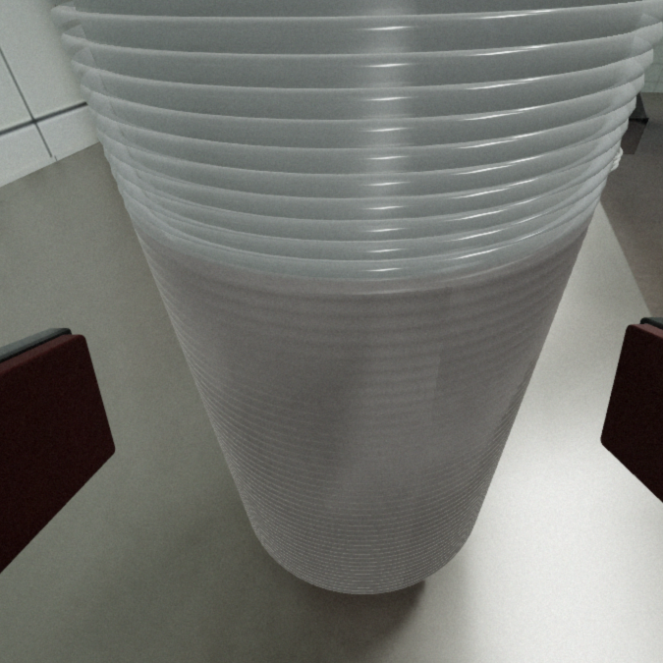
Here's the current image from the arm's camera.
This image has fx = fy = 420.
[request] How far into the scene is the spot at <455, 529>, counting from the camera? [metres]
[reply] 0.136 metres
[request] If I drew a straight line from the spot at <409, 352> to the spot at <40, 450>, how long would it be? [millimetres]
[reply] 59 millimetres
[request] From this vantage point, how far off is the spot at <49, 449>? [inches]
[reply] 2.5 inches
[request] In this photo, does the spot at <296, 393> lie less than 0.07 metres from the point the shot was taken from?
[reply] nope
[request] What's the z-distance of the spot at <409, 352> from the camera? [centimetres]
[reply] 7.6 centimetres
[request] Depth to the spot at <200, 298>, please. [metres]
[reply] 0.081 metres
